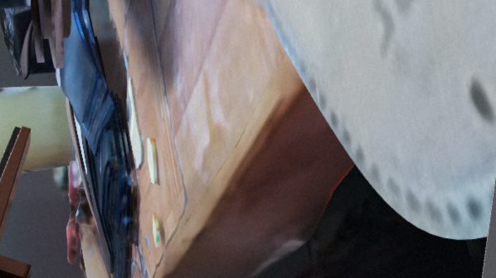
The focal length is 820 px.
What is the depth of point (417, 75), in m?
0.154
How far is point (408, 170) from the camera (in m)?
0.160
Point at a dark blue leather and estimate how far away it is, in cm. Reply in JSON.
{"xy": [97, 84], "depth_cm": 57.7}
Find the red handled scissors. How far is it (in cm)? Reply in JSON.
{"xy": [73, 244], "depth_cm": 90.5}
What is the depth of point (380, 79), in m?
0.170
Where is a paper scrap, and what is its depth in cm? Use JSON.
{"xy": [138, 152], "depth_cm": 54.5}
